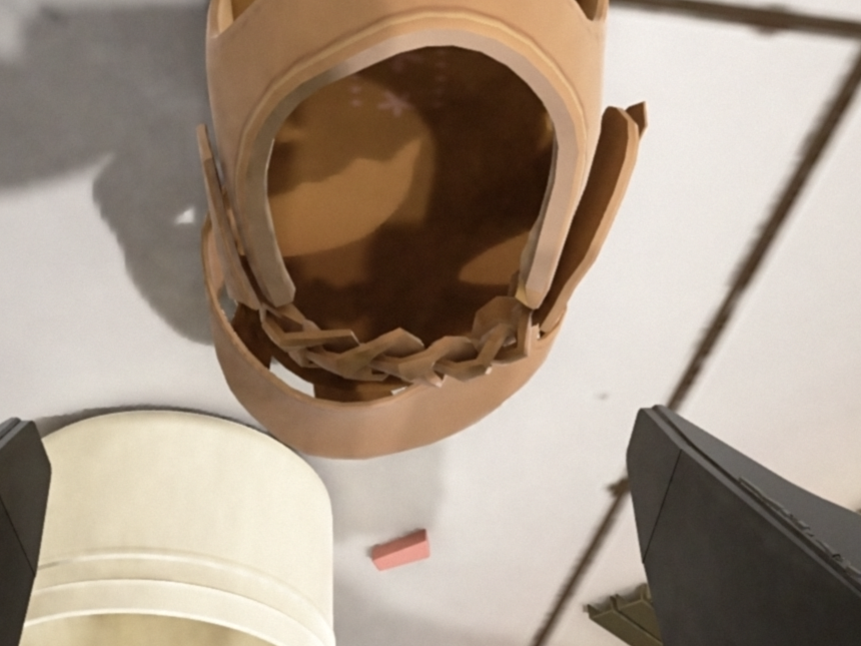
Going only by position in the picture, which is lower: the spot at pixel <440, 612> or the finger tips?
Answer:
The spot at pixel <440, 612>.
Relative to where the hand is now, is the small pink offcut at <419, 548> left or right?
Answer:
Right.
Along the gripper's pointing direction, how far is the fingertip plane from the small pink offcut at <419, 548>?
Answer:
8.1 centimetres.
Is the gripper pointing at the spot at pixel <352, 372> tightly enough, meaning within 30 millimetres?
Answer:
Yes.
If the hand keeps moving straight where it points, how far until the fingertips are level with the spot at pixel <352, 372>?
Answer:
1.9 centimetres.
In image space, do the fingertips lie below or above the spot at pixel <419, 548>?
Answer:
Above.
